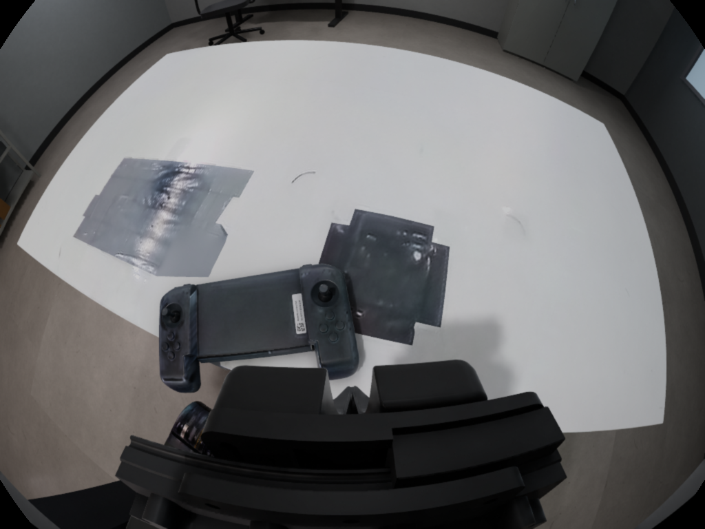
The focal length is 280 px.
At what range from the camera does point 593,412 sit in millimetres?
245

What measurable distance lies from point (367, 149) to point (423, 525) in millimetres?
432

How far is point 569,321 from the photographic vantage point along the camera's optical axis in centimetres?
29.8

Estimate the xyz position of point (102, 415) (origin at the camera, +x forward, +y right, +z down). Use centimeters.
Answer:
(82.7, -117.1, 70.7)

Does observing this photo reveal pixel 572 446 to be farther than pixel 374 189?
Yes

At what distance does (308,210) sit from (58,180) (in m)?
0.685

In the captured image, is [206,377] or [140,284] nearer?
[140,284]

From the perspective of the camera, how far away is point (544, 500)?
2.354 ft

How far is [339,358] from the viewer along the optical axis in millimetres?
257

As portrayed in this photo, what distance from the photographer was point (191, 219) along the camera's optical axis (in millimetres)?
352

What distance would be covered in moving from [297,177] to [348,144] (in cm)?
9.7

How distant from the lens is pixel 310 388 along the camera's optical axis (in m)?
0.046

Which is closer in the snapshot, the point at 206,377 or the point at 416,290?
the point at 416,290

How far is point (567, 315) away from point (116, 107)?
1.091m

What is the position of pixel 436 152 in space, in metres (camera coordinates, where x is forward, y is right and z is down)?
(0.406, 0.130, -0.174)

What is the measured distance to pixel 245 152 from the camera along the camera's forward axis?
0.403m

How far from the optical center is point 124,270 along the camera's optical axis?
319 mm

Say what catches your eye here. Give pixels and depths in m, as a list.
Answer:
- black controller (266, 299): 0.294 m
